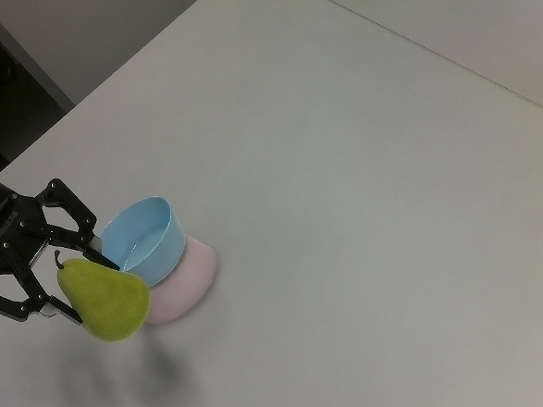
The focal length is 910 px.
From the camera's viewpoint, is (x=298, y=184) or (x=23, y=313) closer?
(x=23, y=313)

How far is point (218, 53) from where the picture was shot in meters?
1.478

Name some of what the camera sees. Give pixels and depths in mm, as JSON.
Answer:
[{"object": "green pear", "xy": [94, 289], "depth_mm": 828}]

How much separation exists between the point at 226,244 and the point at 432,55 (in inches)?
13.76

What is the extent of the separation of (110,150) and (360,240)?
24.14 inches

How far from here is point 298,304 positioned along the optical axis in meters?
0.965

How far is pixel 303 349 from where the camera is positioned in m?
0.916

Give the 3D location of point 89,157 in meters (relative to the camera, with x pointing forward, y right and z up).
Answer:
(1.488, -0.299, 0.075)

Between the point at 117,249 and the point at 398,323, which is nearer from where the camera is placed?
the point at 398,323

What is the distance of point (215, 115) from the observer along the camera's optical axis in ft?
4.410

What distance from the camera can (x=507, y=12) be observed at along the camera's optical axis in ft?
3.633

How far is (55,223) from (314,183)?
1.628 feet

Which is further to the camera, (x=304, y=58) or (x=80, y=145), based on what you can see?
(x=80, y=145)

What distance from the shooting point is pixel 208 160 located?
4.163ft

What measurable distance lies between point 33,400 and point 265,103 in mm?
507

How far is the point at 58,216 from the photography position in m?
1.409

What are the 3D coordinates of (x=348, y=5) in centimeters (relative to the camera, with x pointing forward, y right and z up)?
(134.2, 11.4, 29.3)

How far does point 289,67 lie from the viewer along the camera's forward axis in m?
1.318
